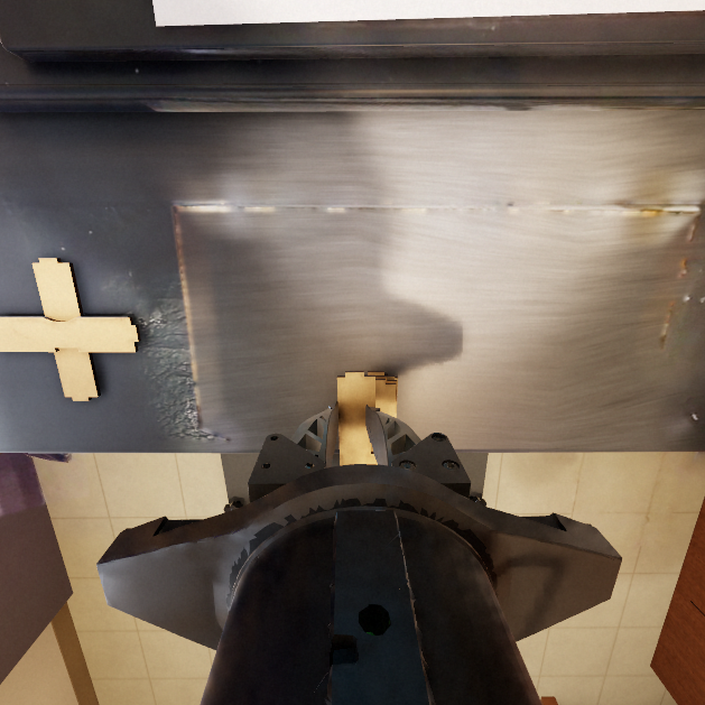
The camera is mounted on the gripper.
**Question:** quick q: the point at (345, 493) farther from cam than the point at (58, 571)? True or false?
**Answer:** False.

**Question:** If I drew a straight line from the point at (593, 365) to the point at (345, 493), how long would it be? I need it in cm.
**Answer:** 21 centimetres.

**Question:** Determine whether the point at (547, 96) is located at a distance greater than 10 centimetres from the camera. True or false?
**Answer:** True.

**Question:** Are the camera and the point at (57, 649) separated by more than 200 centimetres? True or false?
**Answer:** False.

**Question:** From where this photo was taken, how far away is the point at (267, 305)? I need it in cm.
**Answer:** 22 centimetres.

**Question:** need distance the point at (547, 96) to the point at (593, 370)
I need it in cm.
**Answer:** 16 centimetres.

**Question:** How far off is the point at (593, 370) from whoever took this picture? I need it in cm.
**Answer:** 23 centimetres.

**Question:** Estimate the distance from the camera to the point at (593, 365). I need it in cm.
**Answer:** 23 centimetres.

